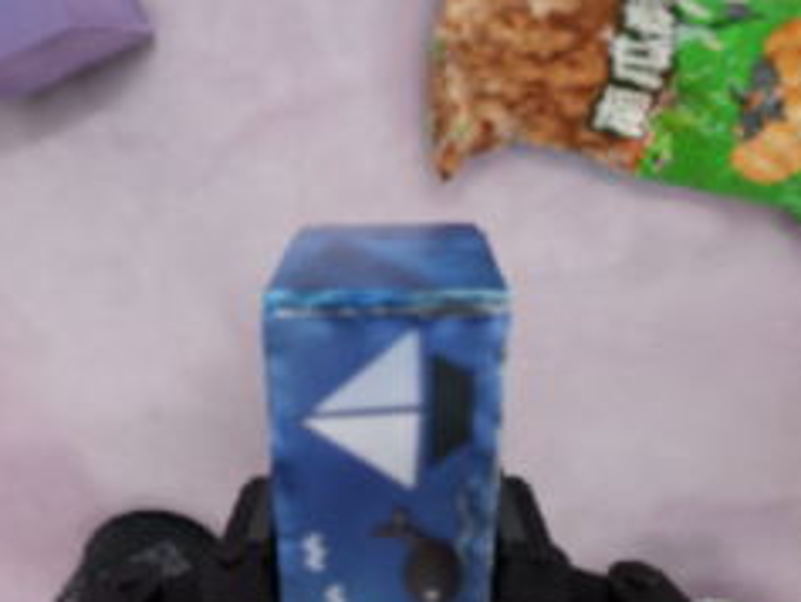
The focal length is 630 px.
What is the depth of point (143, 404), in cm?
32.0
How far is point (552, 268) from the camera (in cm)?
29.4
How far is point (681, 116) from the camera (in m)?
0.237
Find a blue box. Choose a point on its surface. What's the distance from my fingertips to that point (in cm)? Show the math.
Where the fingertips would meet: at (386, 499), depth ~ 17.0 cm
Blue box: at (424, 306), depth ~ 12.1 cm
Forward = object depth - fingertip depth = 12.1 - 17.0 = -4.9 cm
Right of the fingertips ~ 0.8 cm
Down from the fingertips ~ -5.5 cm
Total distance = sqrt(forward**2 + right**2 + down**2) = sqrt((-4.9)**2 + 0.8**2 + (-5.5)**2) = 7.4 cm
